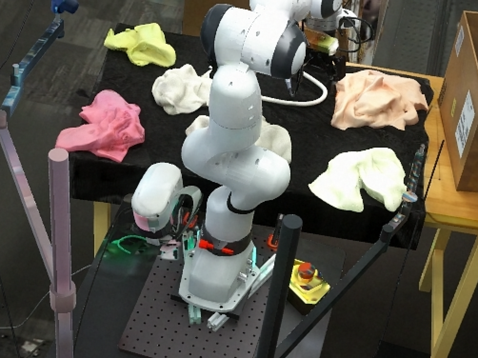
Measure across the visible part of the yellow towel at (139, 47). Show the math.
True size ≈ 12.5 cm
Opposite edges: (139, 65), (140, 24)
Size in pixels = √((140 − 139)² + (65 − 24)²) = 41 px
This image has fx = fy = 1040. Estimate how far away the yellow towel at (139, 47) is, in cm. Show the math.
Distance = focal length × true size ÷ size in pixels = 1040 × 12.5 ÷ 41 = 317.1 cm
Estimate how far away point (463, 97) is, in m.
2.776
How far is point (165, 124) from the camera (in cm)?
284.1
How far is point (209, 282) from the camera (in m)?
2.426
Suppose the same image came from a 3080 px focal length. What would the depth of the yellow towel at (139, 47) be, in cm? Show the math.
Distance = focal length × true size ÷ size in pixels = 3080 × 12.5 ÷ 41 = 939.0 cm
